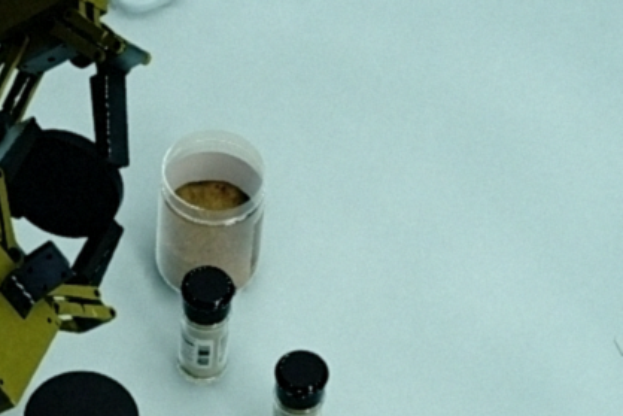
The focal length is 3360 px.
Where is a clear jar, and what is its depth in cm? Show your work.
Position in the image: (219, 206)
Edges: (158, 208), (263, 214)
Span in the image = sqrt((263 - 158)**2 + (214 - 208)**2) = 105 px
True span ~ 8.2 cm
Depth = focal length * true span / span in the image = 3360 * 8.2 / 105 = 262.4 cm
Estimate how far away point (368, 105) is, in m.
2.78
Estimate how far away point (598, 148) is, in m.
2.76
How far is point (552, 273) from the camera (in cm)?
268.8
